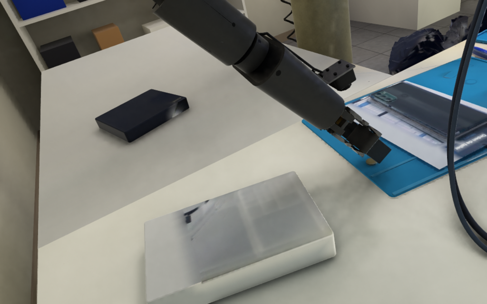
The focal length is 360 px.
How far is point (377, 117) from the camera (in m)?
0.551
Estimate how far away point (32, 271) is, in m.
1.471
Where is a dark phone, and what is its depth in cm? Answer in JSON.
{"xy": [420, 102], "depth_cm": 54.5}
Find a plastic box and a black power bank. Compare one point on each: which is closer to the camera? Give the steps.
Plastic box: pixel (267, 229), depth ≈ 37.4 cm
Black power bank: pixel (134, 112), depth ≈ 74.4 cm
Comparison: 37.4 < 74.4
Answer: plastic box
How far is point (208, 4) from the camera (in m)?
0.292
